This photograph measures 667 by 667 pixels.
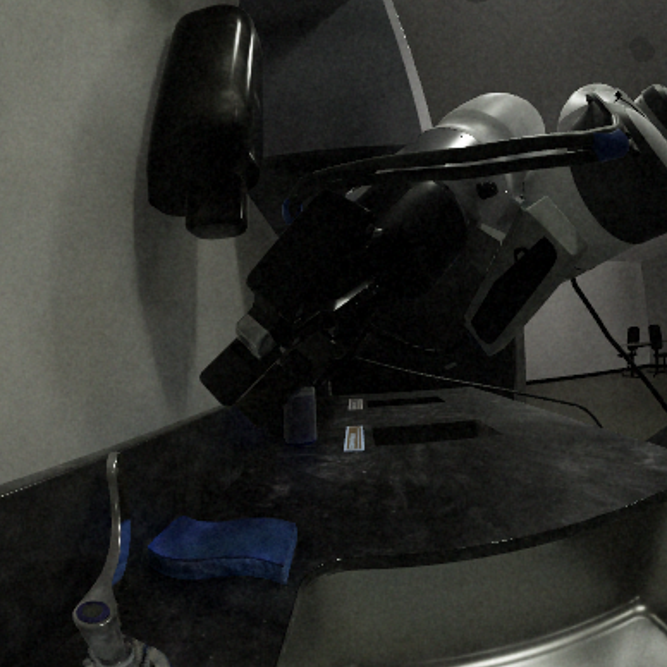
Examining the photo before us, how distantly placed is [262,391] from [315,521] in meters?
0.17

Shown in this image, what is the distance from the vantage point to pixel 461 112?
0.22 meters

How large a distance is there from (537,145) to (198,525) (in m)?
0.34

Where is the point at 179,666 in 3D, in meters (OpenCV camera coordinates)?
(-0.075, 0.174, 0.108)

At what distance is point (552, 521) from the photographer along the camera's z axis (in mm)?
237

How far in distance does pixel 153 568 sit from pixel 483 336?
0.31 metres

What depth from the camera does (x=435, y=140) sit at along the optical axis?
20.0cm

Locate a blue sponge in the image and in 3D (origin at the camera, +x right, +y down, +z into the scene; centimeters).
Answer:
(205, 540), at (-9.5, 15.9, 22.0)

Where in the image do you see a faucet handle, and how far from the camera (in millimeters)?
[95,624], 73 millimeters

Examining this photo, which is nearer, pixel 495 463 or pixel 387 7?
pixel 495 463

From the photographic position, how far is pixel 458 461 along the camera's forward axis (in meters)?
0.44

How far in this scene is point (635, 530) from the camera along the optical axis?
0.22m

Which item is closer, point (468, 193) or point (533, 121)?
point (468, 193)

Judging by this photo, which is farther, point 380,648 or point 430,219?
point 380,648

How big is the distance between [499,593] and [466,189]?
324mm

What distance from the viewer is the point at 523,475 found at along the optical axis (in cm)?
35.6

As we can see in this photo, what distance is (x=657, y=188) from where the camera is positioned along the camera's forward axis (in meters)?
0.13

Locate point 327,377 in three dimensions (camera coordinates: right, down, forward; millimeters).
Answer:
(-4, 30, 233)

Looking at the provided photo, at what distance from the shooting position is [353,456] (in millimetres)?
513
